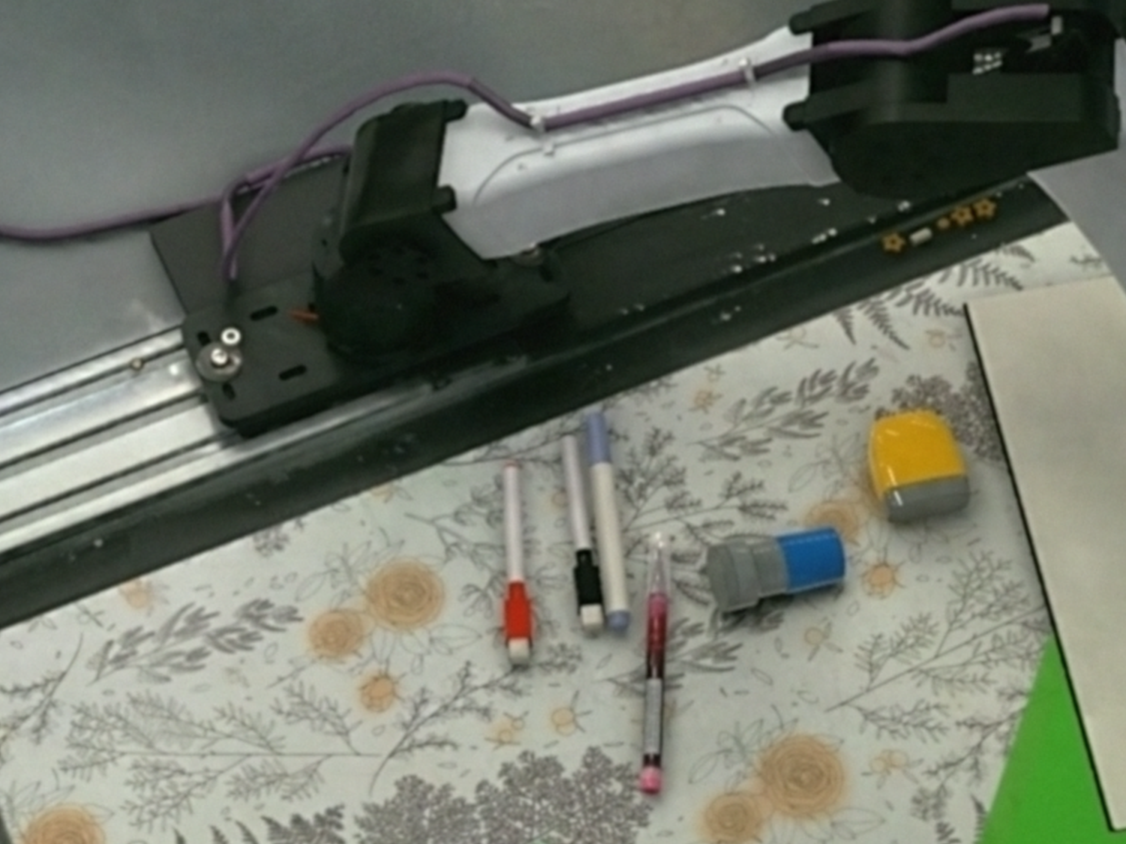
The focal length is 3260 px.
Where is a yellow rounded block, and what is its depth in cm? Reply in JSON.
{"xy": [910, 448], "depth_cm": 166.5}
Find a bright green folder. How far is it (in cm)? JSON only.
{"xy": [1060, 832], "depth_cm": 158.7}
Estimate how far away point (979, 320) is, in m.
1.71
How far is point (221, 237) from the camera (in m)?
1.74
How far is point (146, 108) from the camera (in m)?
1.80
